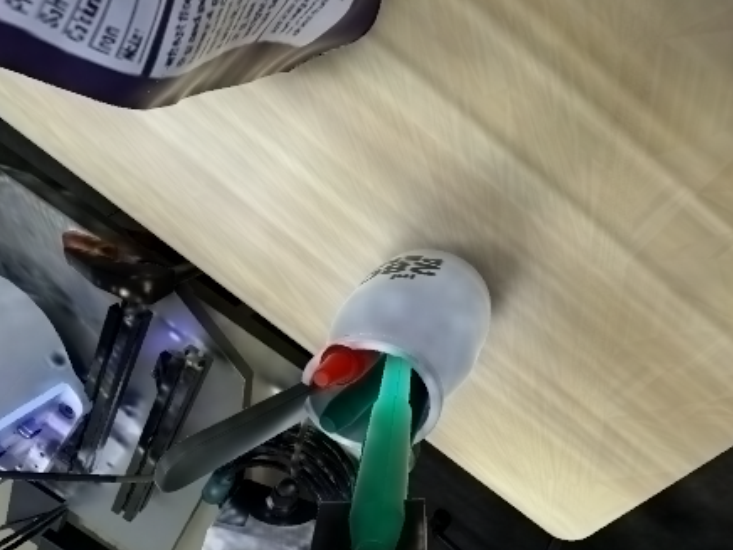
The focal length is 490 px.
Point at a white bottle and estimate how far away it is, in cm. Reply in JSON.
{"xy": [448, 327], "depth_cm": 19.0}
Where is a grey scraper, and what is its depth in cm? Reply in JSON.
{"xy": [231, 446], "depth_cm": 16.3}
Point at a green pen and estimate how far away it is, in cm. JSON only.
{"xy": [377, 518], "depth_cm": 8.8}
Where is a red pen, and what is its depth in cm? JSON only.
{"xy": [333, 360], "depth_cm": 16.1}
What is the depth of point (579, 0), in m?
0.19
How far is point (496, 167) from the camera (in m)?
0.23
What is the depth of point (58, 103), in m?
0.27
